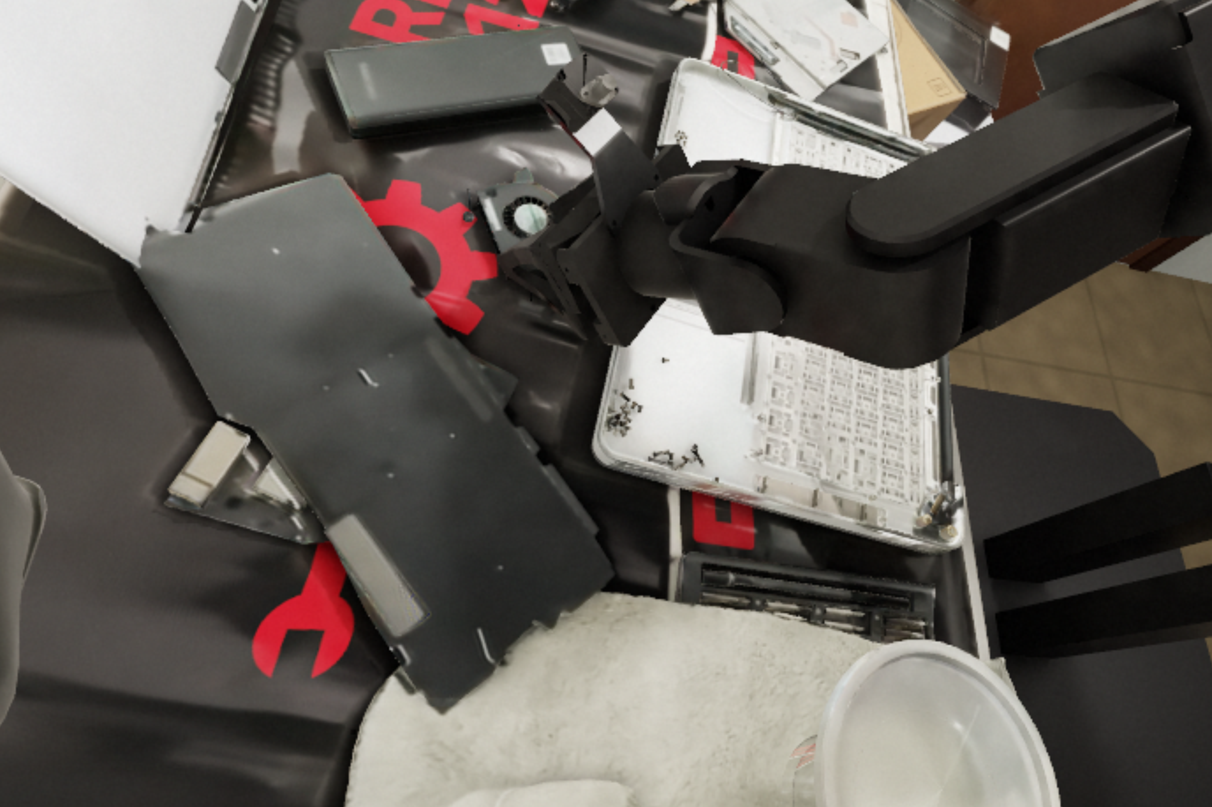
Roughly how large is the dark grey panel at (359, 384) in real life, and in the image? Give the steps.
Real size ≈ 28.3 cm
Opposite edges: (228, 202), (531, 622)
Size in pixels = √((531 - 228)² + (622 - 202)²) = 518 px
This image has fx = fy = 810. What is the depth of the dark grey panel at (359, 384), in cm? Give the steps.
Distance from the camera = focal length · real size / size in pixels = 810 · 28.3 / 518 = 44.3 cm
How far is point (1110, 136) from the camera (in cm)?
33.0
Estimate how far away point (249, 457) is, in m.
0.406
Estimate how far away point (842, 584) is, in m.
0.463
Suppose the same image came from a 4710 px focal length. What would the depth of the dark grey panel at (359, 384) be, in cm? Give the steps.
Distance from the camera = focal length · real size / size in pixels = 4710 · 28.3 / 518 = 257.3 cm
